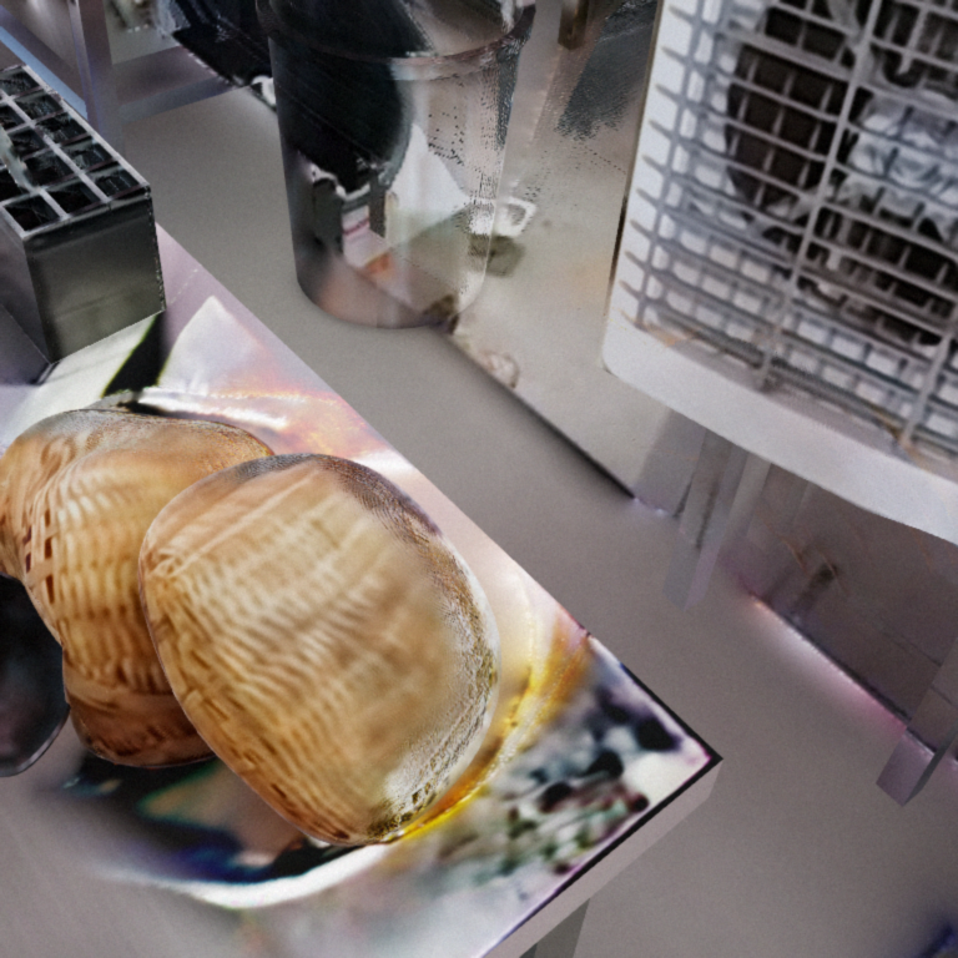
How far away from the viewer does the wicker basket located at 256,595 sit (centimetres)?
The wicker basket located at 256,595 sits about 52.2 centimeters away.
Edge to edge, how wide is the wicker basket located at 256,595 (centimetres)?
It's about 14.1 centimeters across.
